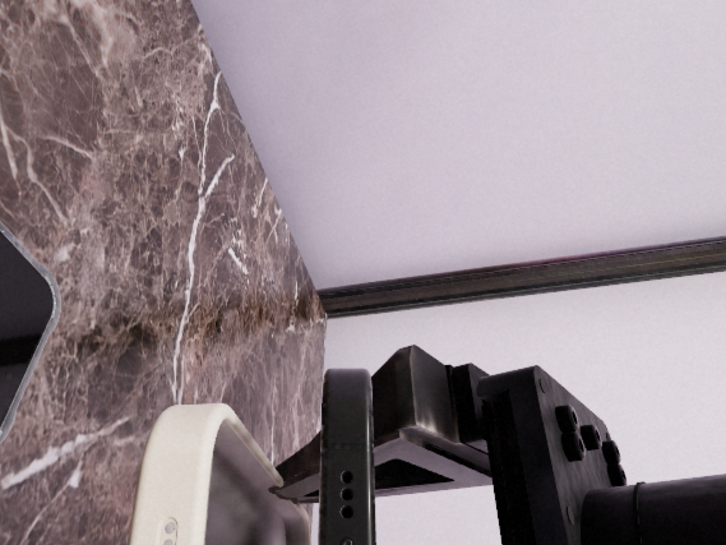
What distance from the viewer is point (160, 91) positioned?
1.228ft

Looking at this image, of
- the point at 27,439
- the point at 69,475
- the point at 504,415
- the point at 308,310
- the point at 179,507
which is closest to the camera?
the point at 179,507

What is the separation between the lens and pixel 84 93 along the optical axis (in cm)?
29.3

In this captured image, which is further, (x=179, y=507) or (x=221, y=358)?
(x=221, y=358)

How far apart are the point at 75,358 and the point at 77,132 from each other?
4.40 inches

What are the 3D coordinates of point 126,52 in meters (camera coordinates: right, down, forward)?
(-0.142, -0.131, 0.339)

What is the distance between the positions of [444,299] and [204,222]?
40.4 cm

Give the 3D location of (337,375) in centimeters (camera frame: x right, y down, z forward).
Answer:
(-0.4, 1.6, 9.4)

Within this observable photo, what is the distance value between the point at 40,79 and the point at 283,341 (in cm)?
34.3

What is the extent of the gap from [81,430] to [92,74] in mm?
182

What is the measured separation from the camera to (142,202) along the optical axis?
336 millimetres

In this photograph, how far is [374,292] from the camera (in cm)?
76.9

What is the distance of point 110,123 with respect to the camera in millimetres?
313

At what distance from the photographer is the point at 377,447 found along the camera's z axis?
0.143m

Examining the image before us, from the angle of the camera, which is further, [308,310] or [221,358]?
[308,310]

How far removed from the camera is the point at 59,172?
0.266 metres

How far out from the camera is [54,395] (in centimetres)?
24.6
